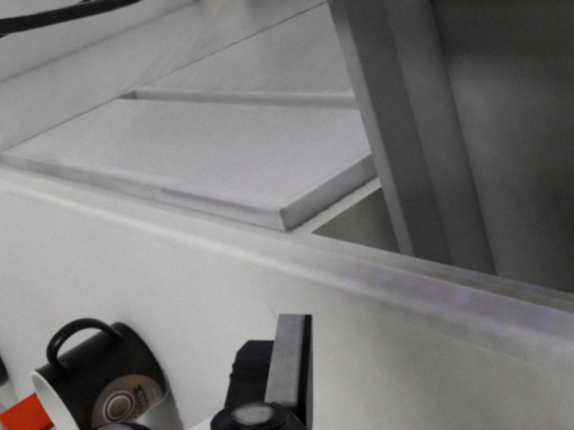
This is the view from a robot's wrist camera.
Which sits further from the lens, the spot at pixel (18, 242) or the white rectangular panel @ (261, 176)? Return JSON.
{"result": "spot at pixel (18, 242)"}
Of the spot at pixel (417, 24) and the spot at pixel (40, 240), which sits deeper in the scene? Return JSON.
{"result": "spot at pixel (40, 240)"}
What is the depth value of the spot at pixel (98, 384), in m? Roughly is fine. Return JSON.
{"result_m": 0.73}
